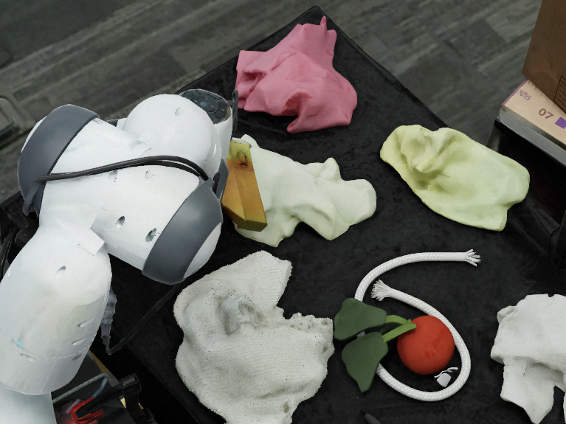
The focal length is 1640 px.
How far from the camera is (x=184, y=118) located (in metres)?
1.679

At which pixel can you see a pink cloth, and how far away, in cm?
(288, 71), 242.8 cm

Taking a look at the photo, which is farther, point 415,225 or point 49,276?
point 415,225

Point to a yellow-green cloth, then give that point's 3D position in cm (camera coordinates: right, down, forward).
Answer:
(480, 191), at (28.6, -3.0, 236.6)

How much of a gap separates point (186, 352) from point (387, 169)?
17.24 inches

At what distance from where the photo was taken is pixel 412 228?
7.768 ft

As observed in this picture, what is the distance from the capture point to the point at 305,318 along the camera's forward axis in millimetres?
2273

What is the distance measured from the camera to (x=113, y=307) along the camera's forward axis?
196.0cm

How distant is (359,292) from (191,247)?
2.383 ft

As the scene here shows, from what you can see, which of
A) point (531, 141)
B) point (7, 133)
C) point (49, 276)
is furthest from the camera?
point (7, 133)

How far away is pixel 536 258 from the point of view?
2.339 metres

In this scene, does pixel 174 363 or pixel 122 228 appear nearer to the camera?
pixel 122 228

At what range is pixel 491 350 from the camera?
7.289 feet

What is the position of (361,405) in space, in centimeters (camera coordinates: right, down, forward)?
(10.6, 26.0, 220.3)

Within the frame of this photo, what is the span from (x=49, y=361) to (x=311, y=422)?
619 mm

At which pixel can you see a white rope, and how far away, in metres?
(380, 288), 2.296 metres

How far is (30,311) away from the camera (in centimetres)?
160.2

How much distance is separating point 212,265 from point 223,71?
356mm

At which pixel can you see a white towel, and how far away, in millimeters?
(229, 327), 2196 millimeters

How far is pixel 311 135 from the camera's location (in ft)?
8.074

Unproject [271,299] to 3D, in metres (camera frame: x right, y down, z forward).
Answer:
(-0.016, 0.121, 2.248)
